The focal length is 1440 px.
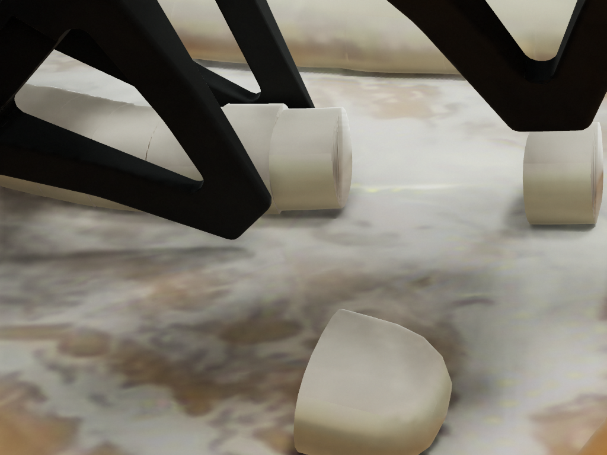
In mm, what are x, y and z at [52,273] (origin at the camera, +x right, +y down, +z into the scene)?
(-57, 10, 329)

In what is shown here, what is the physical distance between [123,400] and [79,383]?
1.3cm

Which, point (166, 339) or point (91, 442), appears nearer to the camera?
point (91, 442)

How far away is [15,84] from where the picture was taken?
31.3 centimetres

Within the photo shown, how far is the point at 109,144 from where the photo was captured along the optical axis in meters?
0.355

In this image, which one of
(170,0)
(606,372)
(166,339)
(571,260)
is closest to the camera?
(606,372)

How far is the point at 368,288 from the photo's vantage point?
1.017 ft

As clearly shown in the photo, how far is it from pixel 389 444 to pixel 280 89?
5.67 inches

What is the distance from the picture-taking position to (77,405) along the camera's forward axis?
273 millimetres

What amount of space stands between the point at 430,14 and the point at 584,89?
0.104 feet

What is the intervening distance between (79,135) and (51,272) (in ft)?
0.105

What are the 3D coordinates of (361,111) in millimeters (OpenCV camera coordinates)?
(17, -34, 417)

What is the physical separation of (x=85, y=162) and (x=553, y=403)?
4.77 inches

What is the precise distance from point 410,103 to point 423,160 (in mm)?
46

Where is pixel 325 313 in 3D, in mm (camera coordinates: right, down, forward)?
(5, 18, 301)

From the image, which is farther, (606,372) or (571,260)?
(571,260)

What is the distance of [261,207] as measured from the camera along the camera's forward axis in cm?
32.6

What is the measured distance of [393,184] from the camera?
0.364 metres

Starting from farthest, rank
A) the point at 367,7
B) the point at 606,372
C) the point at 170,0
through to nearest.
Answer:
the point at 170,0 → the point at 367,7 → the point at 606,372

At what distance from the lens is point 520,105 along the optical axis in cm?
25.5

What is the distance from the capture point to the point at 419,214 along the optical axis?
34.5 cm

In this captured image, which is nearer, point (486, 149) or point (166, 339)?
point (166, 339)

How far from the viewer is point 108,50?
0.301 metres
